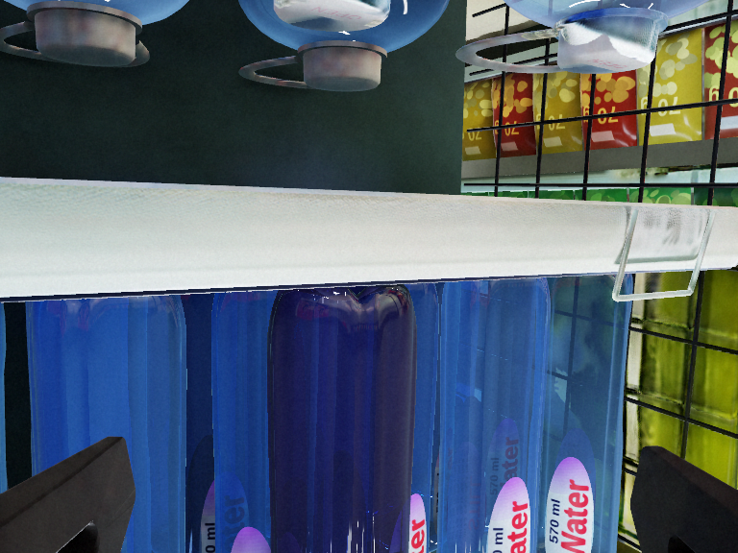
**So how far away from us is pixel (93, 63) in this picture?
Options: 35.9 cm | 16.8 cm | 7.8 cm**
35.9 cm

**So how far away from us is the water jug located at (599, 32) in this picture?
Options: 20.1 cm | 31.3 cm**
31.3 cm

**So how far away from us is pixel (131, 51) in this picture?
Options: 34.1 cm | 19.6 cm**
34.1 cm

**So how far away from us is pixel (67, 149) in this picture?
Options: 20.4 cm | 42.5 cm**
42.5 cm

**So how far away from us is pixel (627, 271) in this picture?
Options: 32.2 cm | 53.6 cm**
32.2 cm

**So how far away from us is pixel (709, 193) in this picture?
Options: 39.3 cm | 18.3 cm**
39.3 cm

